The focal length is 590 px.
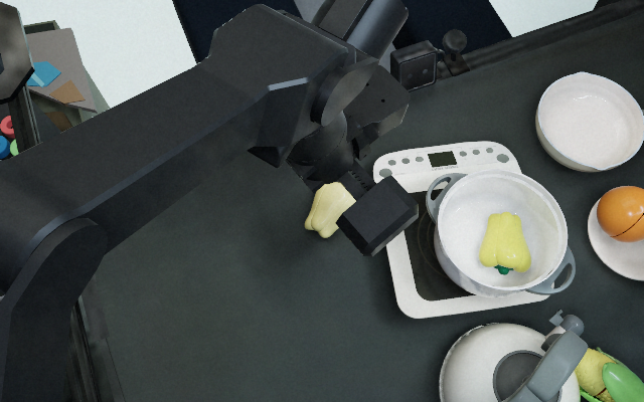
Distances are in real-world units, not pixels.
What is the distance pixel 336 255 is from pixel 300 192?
82 millimetres

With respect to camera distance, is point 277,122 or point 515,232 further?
point 515,232

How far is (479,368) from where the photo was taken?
51.1 centimetres

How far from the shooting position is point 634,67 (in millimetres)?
704

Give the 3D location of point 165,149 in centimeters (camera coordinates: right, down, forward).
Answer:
(-6.4, -2.1, 24.2)

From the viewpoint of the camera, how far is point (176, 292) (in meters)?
0.598

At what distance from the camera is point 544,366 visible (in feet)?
1.476

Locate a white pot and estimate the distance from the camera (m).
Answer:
(462, 209), 0.593 m

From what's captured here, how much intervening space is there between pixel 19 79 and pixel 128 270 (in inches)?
10.19

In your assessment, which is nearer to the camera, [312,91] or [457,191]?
[312,91]

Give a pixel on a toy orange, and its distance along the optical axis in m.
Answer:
(617, 221), 0.579 m

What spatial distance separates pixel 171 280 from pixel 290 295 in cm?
12.3

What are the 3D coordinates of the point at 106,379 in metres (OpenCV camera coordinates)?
(-0.208, 0.172, 0.567)

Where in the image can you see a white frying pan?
[596, 109]

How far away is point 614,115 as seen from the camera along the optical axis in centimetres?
67.3

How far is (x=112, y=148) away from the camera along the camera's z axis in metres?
0.233

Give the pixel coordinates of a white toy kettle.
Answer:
(478,354)

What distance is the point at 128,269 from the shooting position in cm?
60.8

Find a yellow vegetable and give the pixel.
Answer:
(514, 253)

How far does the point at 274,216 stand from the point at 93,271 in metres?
0.408

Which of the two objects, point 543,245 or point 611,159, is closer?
point 543,245

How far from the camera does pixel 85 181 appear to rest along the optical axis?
0.216 meters
